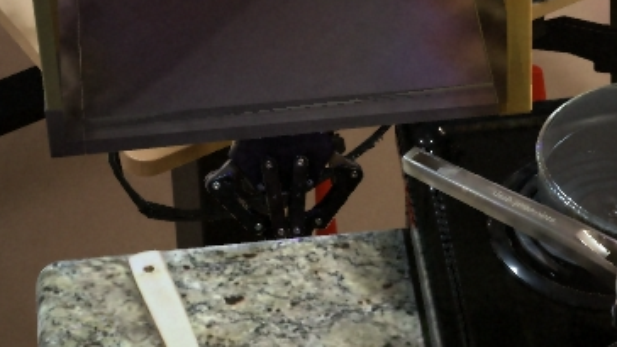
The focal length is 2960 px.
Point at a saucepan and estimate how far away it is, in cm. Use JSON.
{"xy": [543, 225], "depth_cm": 202.8}
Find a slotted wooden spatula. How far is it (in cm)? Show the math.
Pixel: (155, 288)
Endpoints: (145, 308), (179, 294)
Span in pixels = sqrt((179 - 145)**2 + (308 - 294)**2) = 37 px
Physical span ~ 2.8 cm
Depth = focal length * physical span / span in pixels = 2960 * 2.8 / 37 = 224.0 cm
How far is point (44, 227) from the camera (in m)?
3.61
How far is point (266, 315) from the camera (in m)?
2.21
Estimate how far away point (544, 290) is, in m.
2.14
